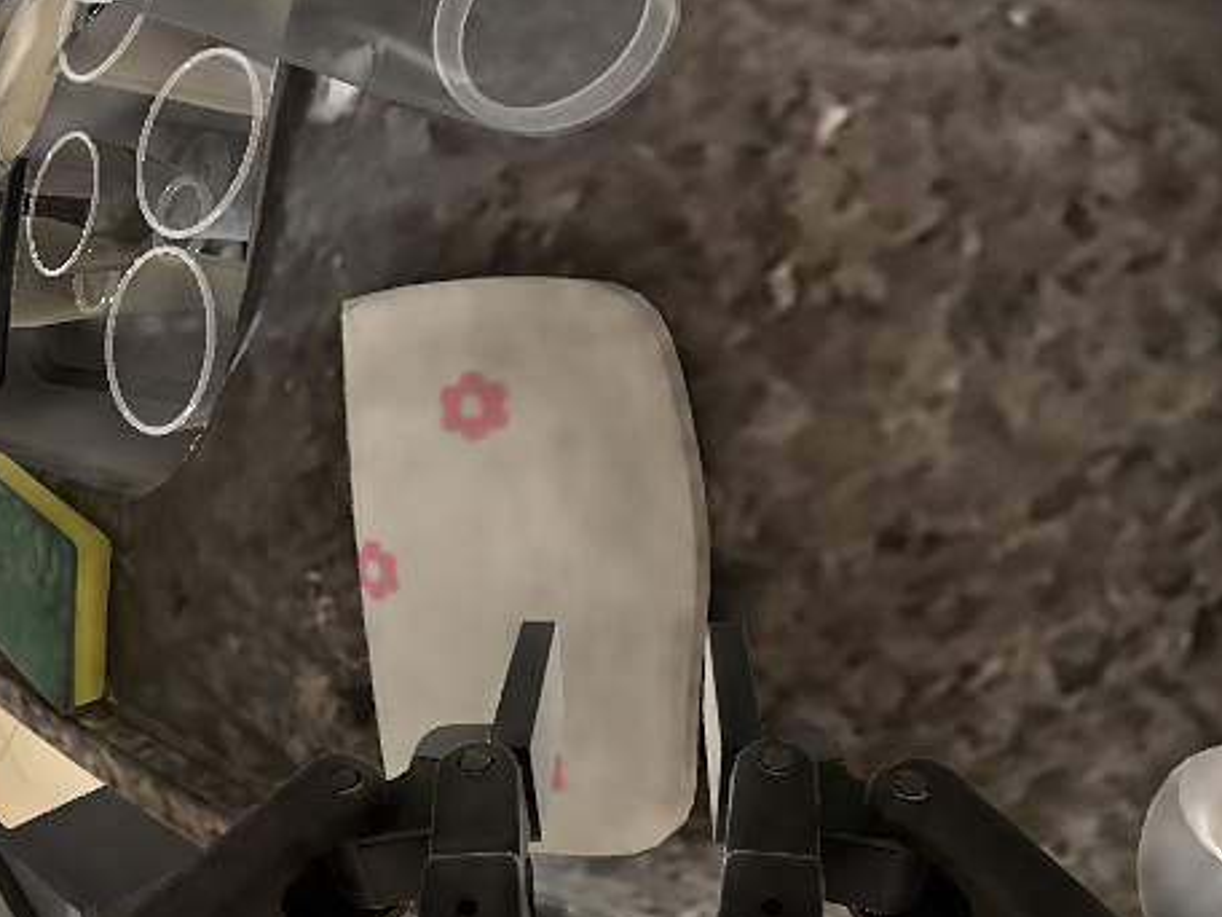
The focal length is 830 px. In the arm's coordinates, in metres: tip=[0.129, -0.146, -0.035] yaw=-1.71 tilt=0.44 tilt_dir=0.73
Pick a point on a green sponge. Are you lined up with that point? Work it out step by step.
Green sponge: pixel (46, 623)
Where the gripper would land: (677, 628)
Gap right in the picture: about -0.258 m
Gap up in the picture: about -0.027 m
Picture right, in the arm's axes = (cos(yaw), sin(yaw)) = (cos(-1.71), sin(-1.71)) = (-0.139, -0.990)
Picture up, in the arm's axes = (-sin(yaw), cos(yaw)) = (0.990, -0.139)
Move = gap right * picture right + gap up * picture up = -0.258 * (-0.139, -0.990) + (-0.027) * (0.990, -0.139) = (0.009, 0.259) m
Target = tip + move = (0.129, -0.146) + (0.009, 0.259) = (0.138, 0.113) m
Distance to move = sqrt(0.009^2 + 0.259^2) = 0.259 m
Lined up (within 0.02 m)? 0.259 >= 0.02, so no
